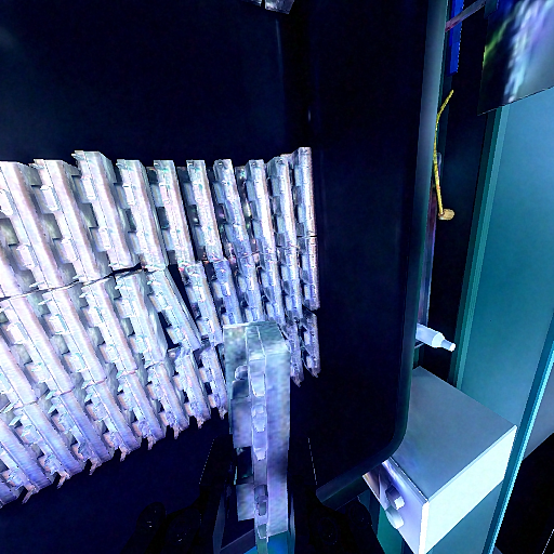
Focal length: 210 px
For the spot at x=368, y=548 and the spot at x=472, y=186, whose distance to the camera is larger?
=> The spot at x=472, y=186.
How far does the spot at x=114, y=234 lie from the point of view of this shot?
=> 16.5 cm.
how far away is the spot at x=266, y=139 from the camera in this shot
=> 21.4 cm.
I need to know which of the spot at x=407, y=500 and the spot at x=237, y=548 is farther from the camera.
=> The spot at x=407, y=500.
